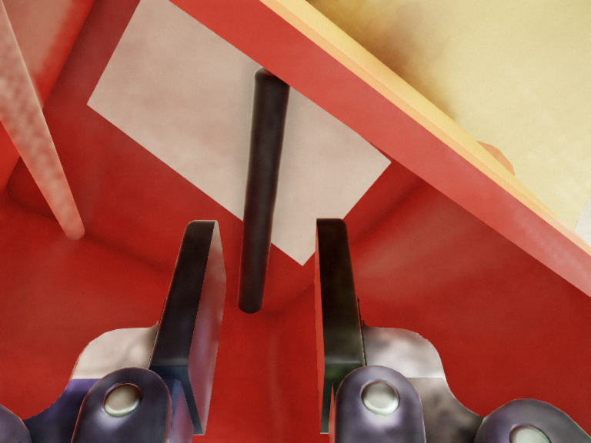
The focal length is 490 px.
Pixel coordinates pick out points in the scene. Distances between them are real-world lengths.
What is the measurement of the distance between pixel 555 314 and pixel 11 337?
0.14 m

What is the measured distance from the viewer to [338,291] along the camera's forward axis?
85mm

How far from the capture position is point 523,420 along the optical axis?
6.4cm

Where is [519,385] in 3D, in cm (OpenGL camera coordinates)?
(5.1, -3.7, -11.0)

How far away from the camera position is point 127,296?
0.16 m

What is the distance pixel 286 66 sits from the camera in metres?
0.04

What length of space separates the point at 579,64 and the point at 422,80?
0.153 feet

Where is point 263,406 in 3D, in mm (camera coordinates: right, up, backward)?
(-11, -65, -171)

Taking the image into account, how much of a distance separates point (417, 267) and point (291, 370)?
0.06 metres

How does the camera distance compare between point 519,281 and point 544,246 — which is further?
point 519,281

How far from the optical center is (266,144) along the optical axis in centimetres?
13.5

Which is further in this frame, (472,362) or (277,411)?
(277,411)

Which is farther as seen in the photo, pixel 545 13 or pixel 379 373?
pixel 545 13

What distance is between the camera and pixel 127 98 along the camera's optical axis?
135mm

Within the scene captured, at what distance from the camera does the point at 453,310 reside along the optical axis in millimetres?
132

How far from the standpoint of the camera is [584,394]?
0.10m

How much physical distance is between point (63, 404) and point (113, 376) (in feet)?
0.04
